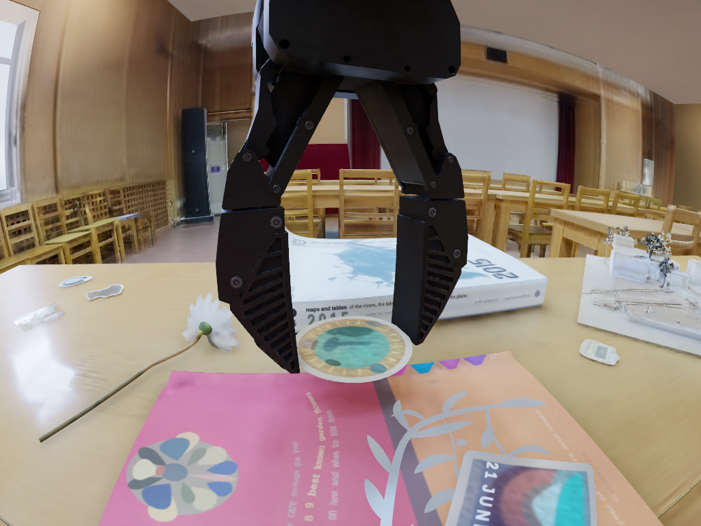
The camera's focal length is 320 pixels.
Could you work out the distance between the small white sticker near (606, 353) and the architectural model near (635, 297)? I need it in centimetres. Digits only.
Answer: 15.9
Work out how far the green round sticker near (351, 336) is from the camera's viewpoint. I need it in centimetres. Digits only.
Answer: 16.7
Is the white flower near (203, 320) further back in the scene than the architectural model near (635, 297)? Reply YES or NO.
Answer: NO
